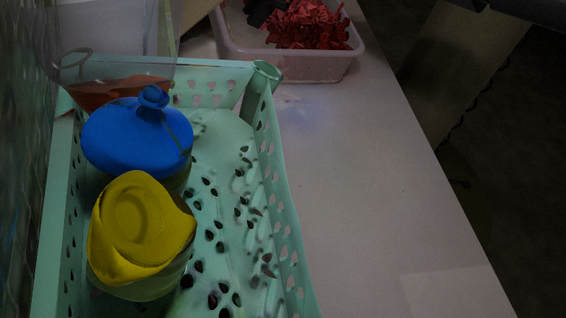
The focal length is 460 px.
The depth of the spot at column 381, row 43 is 7.5 ft.
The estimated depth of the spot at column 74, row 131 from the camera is 1.1 ft.
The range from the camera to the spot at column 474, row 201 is 4.1 ft.
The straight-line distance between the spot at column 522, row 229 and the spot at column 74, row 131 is 5.8 ft.
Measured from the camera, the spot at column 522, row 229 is 5.7 ft away.
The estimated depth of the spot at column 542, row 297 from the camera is 5.1 ft.
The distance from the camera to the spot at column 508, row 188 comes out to 6.1 ft.
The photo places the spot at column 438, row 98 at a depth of 2.8 ft.
